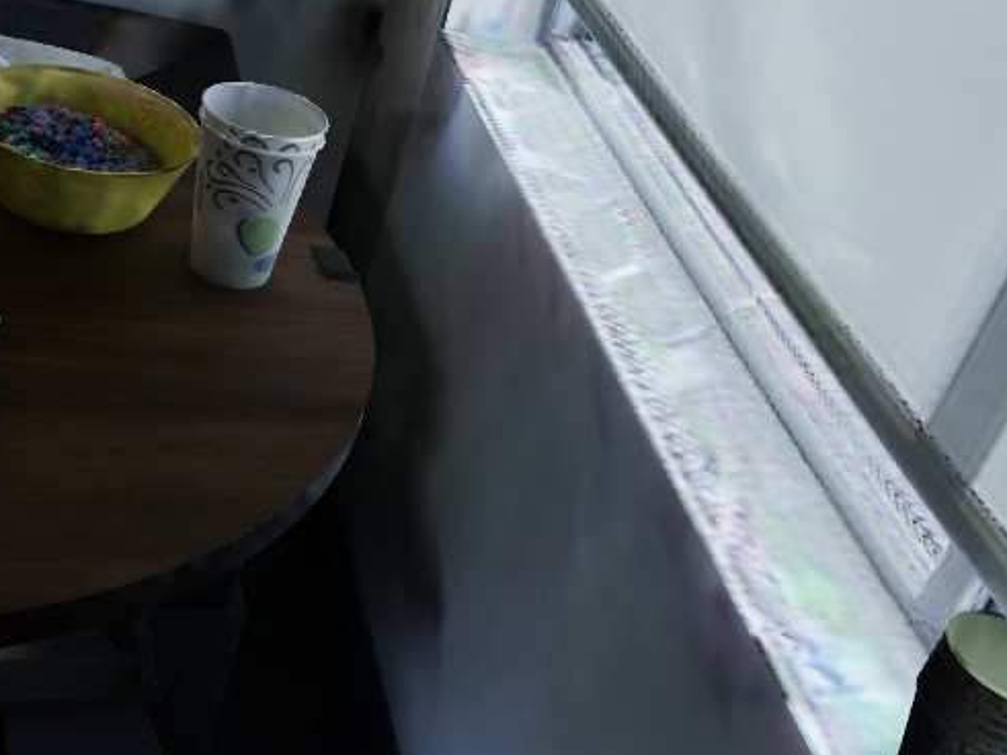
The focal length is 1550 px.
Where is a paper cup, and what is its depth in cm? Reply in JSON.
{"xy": [271, 120], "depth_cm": 110.8}
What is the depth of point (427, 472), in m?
2.076
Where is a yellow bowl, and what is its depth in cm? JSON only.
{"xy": [62, 187], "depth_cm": 106.8}
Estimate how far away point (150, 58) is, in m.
2.247
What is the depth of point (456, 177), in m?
2.095
